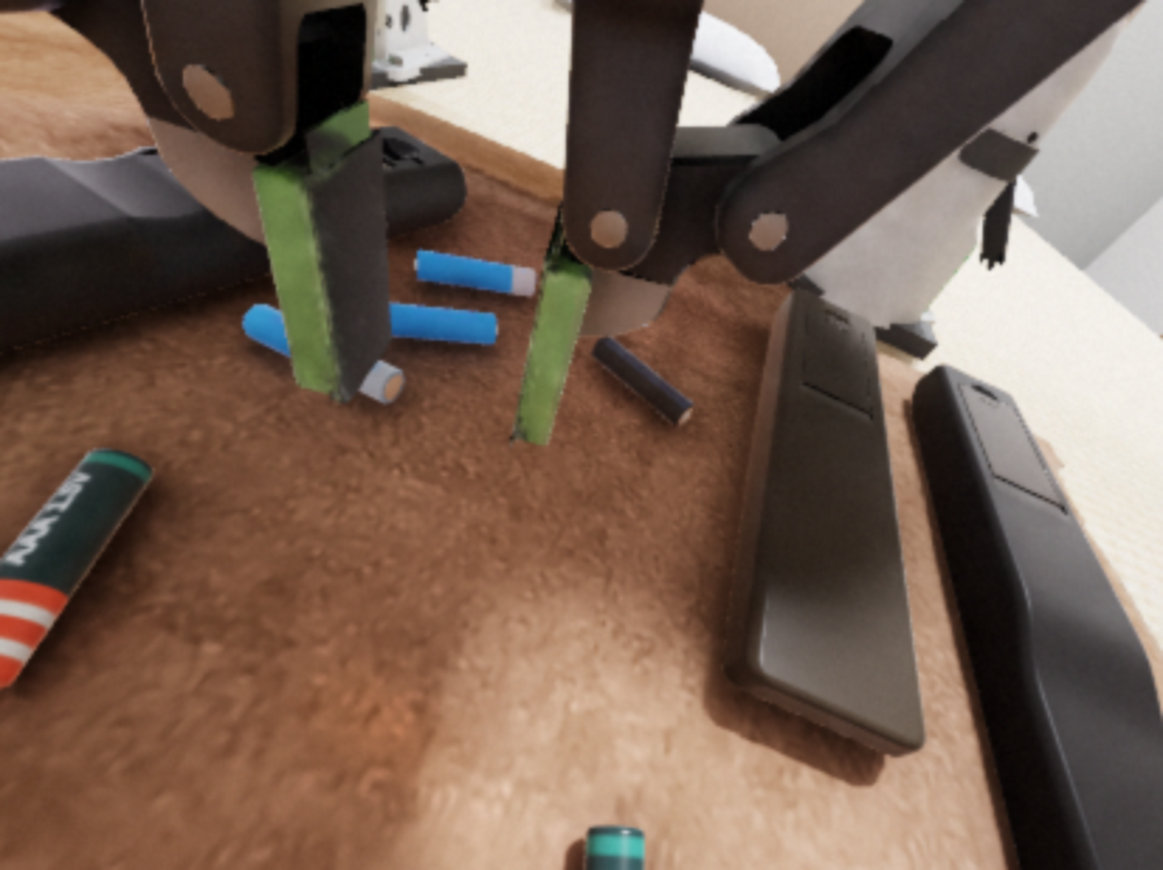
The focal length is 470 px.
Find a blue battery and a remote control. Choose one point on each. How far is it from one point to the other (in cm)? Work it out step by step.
Blue battery: at (497, 277), depth ≈ 18.0 cm
Remote control: at (812, 446), depth ≈ 15.6 cm
Offset in the image plane ≈ 13.0 cm
Depth offset = 18.0 - 15.6 = 2.4 cm
Distance = √(offset in the image plane² + depth offset²) = √(13.0² + 2.4²) = 13.2 cm
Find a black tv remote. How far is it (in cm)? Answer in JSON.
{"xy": [1020, 592], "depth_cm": 13.6}
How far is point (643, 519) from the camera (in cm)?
13.8
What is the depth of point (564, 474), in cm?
14.0
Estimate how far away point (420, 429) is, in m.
0.134
